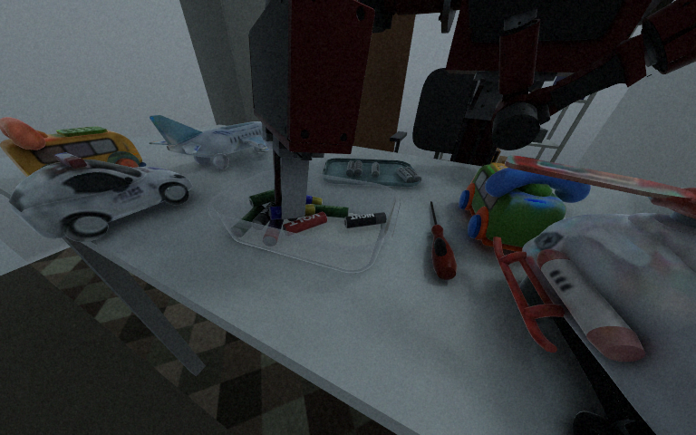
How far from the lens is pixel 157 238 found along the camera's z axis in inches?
8.36

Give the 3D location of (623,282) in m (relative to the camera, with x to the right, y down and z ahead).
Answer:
(0.133, 0.031, 0.098)

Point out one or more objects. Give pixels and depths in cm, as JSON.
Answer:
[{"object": "red screwdriver", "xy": [442, 254], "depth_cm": 18.3}, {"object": "black battery", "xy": [381, 219], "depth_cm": 23.8}, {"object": "white toy police car", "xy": [71, 211], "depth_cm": 18.9}, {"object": "toy airplane", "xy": [231, 135], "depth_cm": 38.1}]

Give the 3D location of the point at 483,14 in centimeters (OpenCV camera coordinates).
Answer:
(21.3, -32.0, 31.9)

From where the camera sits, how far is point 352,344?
0.440 ft

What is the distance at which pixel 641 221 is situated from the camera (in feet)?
0.343

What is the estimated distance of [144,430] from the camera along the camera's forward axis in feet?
2.246

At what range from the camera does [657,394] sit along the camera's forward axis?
8.2cm

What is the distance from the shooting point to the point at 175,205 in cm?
26.4

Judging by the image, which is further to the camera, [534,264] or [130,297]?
[130,297]

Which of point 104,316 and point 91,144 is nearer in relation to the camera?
point 91,144

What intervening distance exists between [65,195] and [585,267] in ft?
1.339

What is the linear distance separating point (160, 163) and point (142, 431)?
3.067ft

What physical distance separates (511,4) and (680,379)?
41.9cm

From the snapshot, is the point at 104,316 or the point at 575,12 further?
the point at 104,316

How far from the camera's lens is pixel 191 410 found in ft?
2.400

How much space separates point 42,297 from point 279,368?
4.447 ft

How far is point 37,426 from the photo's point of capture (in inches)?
26.92
